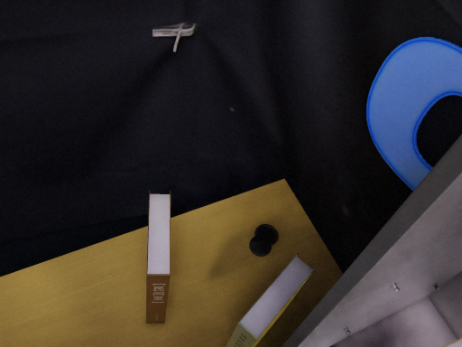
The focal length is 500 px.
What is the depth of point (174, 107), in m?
1.596
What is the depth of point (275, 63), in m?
1.187
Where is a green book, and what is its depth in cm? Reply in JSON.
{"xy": [286, 283], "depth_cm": 89.0}
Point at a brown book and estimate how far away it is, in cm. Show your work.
Location: (161, 219)
Edges: (147, 256), (170, 256)
Size in the image = 170 − 147 = 23 px
Actual size ≈ 4.0 cm
Depth = focal length × actual size / size in the image = 500 × 4.0 / 23 = 87.0 cm
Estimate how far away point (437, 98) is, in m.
0.829
